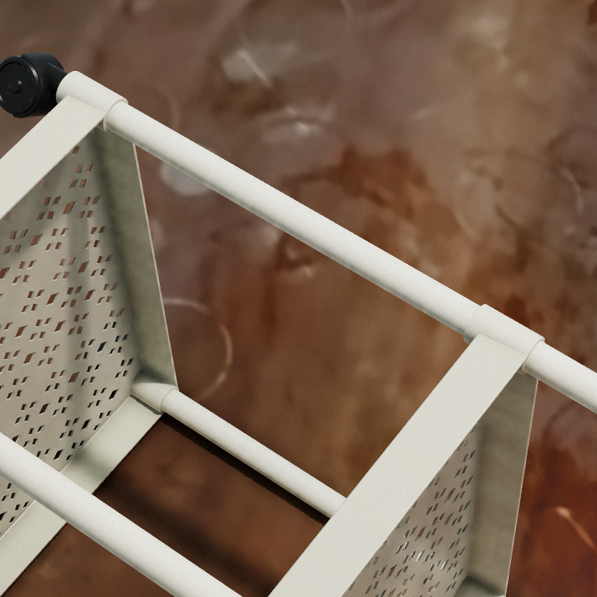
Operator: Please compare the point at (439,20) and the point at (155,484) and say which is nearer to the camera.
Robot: the point at (155,484)
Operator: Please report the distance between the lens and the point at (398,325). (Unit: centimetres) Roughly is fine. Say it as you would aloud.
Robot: one hundred sixteen centimetres
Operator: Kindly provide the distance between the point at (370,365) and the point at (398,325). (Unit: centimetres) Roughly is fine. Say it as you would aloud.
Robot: four centimetres
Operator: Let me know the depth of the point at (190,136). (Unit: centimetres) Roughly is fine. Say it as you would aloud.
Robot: one hundred twenty-six centimetres
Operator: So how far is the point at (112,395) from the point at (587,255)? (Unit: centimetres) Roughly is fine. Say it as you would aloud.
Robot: thirty-three centimetres
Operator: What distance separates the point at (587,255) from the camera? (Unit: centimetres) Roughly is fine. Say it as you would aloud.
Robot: one hundred eighteen centimetres
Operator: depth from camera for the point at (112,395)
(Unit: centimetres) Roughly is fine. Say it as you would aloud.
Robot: one hundred fourteen centimetres
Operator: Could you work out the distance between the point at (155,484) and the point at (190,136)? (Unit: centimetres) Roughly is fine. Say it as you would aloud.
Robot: twenty-eight centimetres
